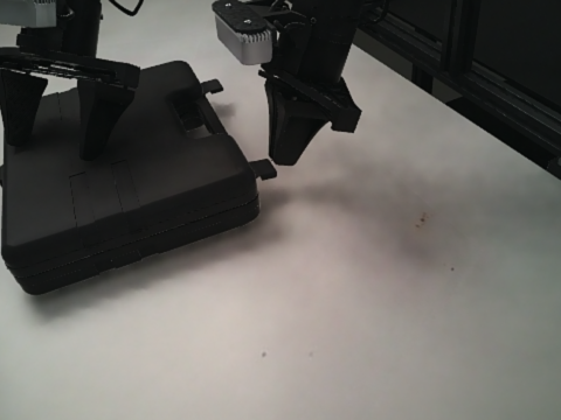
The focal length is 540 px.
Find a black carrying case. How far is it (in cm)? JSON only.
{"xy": [154, 195], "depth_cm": 45.1}
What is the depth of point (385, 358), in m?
0.378
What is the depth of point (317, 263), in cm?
45.3
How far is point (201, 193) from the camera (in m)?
0.454
